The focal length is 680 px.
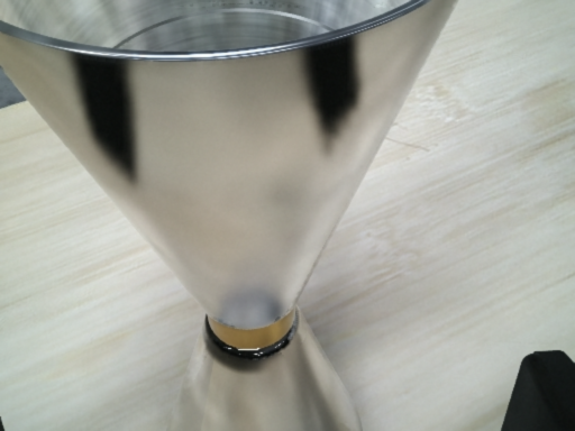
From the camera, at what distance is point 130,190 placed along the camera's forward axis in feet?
0.199

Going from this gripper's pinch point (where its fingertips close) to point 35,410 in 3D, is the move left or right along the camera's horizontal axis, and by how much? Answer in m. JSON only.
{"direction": "left", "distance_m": 0.049}

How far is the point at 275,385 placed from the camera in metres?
0.107

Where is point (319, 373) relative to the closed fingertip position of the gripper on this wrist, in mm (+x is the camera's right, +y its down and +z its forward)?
(11, 0, 13)

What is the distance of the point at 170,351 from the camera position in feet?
0.516

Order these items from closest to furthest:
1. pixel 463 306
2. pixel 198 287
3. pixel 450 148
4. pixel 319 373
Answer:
pixel 198 287 < pixel 319 373 < pixel 463 306 < pixel 450 148

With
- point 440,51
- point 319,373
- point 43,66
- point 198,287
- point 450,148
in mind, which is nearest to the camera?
point 43,66

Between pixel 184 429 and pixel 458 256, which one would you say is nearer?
pixel 184 429

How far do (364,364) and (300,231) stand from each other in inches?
3.64

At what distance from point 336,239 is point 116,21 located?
4.28 inches

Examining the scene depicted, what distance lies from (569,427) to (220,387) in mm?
52

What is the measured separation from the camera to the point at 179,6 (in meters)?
0.083

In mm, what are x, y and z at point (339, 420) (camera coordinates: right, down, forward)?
(10, 38, 125)

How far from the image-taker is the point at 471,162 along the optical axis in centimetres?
19.7

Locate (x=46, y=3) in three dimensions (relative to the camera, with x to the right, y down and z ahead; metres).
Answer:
(-0.025, -0.022, 0.070)

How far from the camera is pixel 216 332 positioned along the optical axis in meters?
0.102

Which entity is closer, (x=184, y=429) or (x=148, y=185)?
(x=148, y=185)

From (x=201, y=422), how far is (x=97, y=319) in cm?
5.7

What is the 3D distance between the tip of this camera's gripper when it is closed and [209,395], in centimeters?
1.2

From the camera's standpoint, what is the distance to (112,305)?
16.6 centimetres

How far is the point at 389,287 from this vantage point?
0.552ft

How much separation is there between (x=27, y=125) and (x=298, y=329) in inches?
5.50

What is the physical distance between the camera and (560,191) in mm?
189

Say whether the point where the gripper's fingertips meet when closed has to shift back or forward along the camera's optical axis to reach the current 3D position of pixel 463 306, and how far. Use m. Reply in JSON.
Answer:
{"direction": "forward", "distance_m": 0.062}

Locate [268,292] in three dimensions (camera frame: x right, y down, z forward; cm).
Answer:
(-0.2, 0.9, 8.3)

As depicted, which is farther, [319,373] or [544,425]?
[319,373]

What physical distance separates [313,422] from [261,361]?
21 mm
